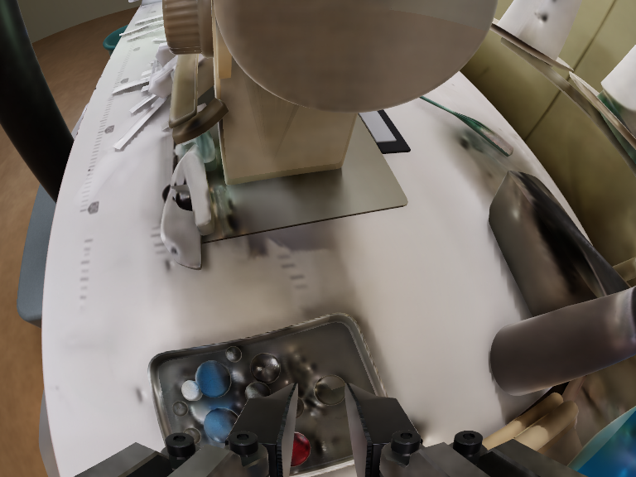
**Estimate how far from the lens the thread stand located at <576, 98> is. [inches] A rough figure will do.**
7 inches.

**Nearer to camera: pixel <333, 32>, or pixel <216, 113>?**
Pixel <333, 32> sits closer.

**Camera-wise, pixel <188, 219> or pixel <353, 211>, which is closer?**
Pixel <188, 219> is the nearer one.

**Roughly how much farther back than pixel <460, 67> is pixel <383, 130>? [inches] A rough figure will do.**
7 inches.

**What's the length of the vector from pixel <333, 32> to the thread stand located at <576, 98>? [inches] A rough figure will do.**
Approximately 10 inches.

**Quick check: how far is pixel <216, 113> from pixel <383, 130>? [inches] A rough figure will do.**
Roughly 7 inches.

